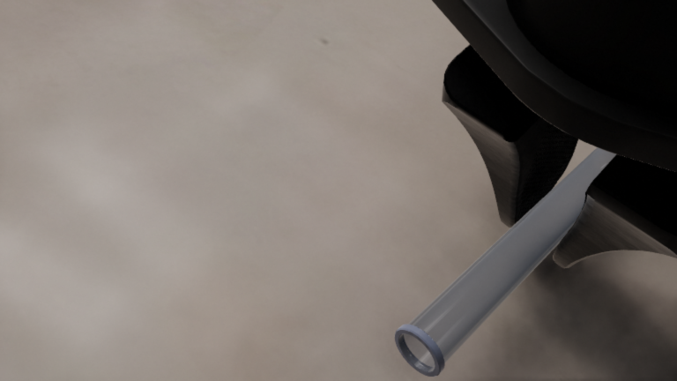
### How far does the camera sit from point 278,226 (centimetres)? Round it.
~18 centimetres.

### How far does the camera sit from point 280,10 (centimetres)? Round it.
~26 centimetres.

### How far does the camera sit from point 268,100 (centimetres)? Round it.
~22 centimetres.

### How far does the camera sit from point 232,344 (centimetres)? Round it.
~15 centimetres.

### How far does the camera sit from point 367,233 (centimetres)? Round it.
~18 centimetres.

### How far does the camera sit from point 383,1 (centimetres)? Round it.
~27 centimetres.

